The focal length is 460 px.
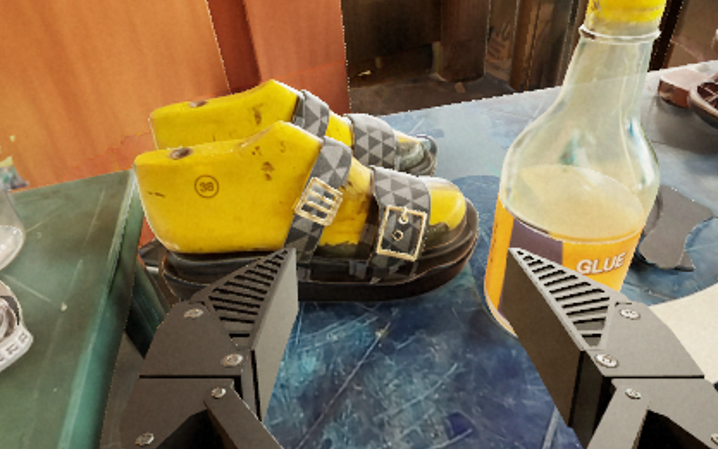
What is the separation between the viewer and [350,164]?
1.141 feet

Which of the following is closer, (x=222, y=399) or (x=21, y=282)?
(x=222, y=399)

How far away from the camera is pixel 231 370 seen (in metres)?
0.11

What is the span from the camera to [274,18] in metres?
1.28

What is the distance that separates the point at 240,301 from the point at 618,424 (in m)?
0.10

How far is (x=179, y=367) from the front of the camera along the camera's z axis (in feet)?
0.36

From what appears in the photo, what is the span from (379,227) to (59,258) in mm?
337

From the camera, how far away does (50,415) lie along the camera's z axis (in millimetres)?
328

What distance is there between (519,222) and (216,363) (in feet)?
0.73

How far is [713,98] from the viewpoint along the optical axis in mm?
507

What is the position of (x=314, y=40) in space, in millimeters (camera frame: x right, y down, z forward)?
(-132, -547, 1350)

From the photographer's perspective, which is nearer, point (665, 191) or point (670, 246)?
point (670, 246)

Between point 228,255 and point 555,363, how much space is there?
28.7 centimetres

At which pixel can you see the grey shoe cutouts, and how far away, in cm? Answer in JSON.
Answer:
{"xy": [667, 243], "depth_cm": 39.4}

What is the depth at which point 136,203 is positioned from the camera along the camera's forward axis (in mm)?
560

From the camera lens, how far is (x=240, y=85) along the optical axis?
54.48 inches

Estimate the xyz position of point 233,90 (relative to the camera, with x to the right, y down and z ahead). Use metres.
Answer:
(-0.379, -0.407, 1.386)

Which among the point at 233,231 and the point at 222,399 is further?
the point at 233,231
